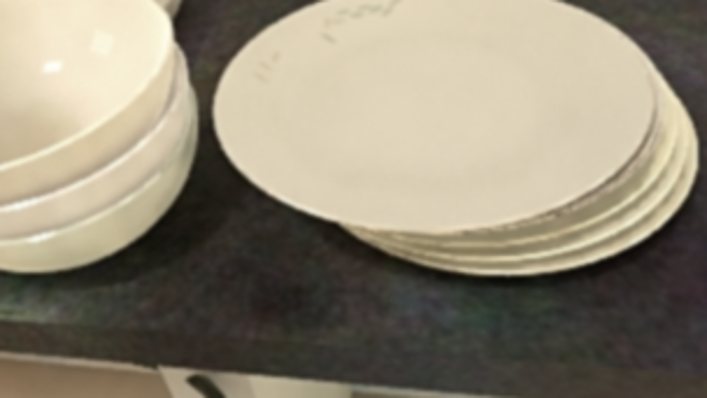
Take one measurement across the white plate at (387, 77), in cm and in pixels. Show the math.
True span ≈ 19.4 cm
Edge pixels: (213, 107), (653, 107)
Span in pixels = 653 − 213 = 440 px
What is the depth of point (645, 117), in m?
0.287
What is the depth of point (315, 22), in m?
0.395
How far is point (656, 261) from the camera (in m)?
0.308
